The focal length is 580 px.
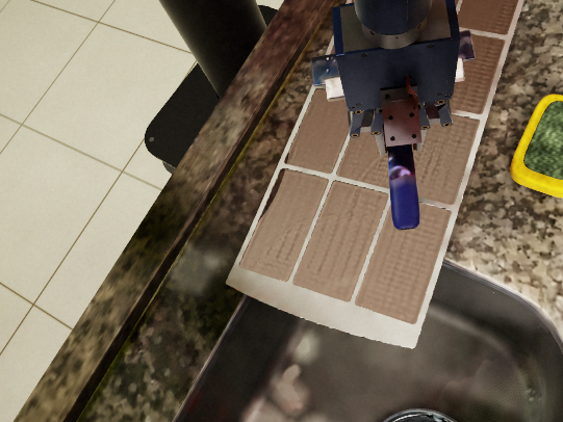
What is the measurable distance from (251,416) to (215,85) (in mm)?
715

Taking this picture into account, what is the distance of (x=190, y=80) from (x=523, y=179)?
41.21 inches

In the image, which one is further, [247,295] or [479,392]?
[479,392]

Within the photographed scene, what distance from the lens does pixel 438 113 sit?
0.49m

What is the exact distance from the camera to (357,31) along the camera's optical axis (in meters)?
0.38

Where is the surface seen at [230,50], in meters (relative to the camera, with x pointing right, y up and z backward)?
(-0.095, 0.301, -1.071)

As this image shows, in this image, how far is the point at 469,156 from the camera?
0.57m

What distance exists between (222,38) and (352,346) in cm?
61.5

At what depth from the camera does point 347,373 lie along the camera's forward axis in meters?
0.70

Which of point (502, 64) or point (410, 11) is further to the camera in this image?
point (502, 64)

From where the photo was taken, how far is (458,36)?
36.2 cm

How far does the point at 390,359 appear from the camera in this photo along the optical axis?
0.69m

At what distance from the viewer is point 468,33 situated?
567mm

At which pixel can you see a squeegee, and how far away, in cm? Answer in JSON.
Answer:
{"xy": [405, 219], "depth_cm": 52.0}

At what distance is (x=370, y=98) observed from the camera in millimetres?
432

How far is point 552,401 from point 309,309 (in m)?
0.26

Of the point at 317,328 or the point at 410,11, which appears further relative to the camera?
the point at 317,328

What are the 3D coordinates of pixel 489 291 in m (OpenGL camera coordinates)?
(0.204, -0.079, -0.559)
